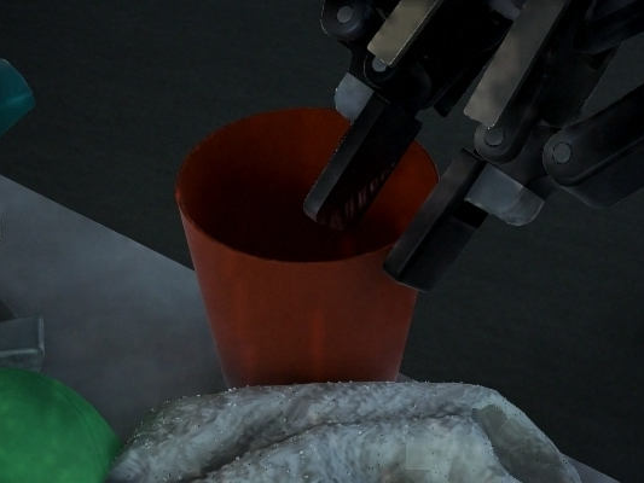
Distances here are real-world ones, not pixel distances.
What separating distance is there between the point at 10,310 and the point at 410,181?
14.8 cm

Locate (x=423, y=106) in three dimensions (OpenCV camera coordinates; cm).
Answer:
(2.8, -3.8, 30.1)

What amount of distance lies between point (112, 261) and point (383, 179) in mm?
147

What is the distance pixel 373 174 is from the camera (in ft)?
0.977

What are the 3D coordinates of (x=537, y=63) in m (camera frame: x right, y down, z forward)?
(0.052, -0.043, 0.258)

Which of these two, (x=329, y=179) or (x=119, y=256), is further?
(x=119, y=256)

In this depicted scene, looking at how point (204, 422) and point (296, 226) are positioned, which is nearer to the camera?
point (204, 422)

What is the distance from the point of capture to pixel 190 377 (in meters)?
0.364

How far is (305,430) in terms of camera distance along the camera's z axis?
0.950ft

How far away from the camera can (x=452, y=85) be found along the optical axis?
310 millimetres

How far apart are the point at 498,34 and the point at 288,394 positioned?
0.116 meters

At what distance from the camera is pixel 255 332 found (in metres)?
0.305

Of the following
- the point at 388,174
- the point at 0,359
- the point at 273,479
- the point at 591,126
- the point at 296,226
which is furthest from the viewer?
the point at 296,226

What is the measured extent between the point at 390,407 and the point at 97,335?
0.126 m

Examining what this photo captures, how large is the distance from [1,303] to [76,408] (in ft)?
0.349

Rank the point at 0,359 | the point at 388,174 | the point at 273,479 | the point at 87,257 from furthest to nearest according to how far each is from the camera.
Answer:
the point at 87,257, the point at 0,359, the point at 388,174, the point at 273,479

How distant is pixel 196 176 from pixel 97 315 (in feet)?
0.295

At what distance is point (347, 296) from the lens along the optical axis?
291 mm

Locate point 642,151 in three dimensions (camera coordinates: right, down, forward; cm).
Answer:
(7.3, -2.1, 24.6)

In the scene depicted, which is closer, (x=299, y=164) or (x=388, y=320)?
(x=388, y=320)

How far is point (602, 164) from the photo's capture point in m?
0.247

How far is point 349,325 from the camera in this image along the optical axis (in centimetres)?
30.0

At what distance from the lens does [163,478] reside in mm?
276
